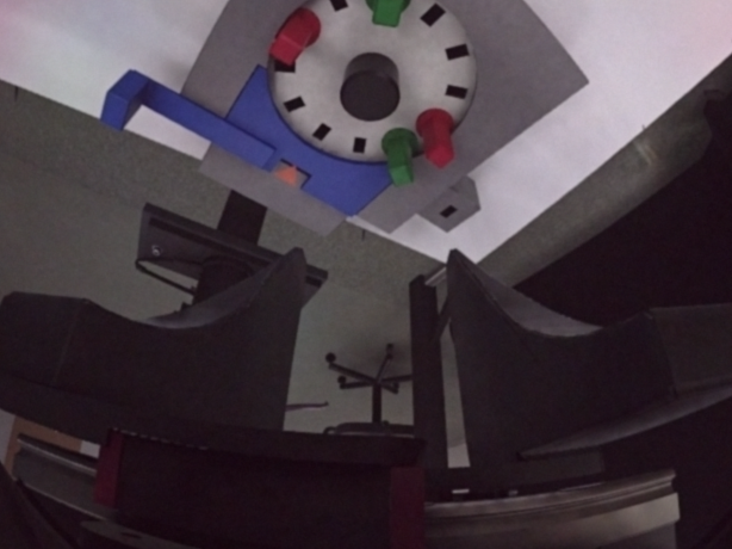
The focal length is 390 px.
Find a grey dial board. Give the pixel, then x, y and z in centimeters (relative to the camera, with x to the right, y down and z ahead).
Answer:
(466, 67), at (5.9, -12.5, 21.0)

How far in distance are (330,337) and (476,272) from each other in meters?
2.00

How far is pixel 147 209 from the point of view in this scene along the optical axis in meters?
0.38

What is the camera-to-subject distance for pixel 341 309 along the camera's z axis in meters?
1.84

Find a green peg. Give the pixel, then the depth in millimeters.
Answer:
(397, 141), 249 millimeters

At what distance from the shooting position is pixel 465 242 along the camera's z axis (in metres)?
0.40

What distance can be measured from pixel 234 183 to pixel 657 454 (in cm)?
104.5

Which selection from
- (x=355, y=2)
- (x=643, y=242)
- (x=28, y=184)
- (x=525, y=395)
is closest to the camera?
(x=525, y=395)

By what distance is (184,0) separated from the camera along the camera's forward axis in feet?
0.67

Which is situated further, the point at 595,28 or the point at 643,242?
the point at 643,242

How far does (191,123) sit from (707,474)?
109.7cm

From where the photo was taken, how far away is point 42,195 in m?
1.25

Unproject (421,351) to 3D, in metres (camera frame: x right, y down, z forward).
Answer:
(0.198, 0.278, 1.396)

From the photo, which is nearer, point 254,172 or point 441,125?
point 441,125

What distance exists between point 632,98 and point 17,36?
0.52 m

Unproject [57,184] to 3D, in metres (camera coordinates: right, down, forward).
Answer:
(-1.233, -0.336, 1.210)

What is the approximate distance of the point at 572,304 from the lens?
3.773 feet

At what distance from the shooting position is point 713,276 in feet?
2.46

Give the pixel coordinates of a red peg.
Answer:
(289, 39)

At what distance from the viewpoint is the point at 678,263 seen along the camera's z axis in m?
0.86
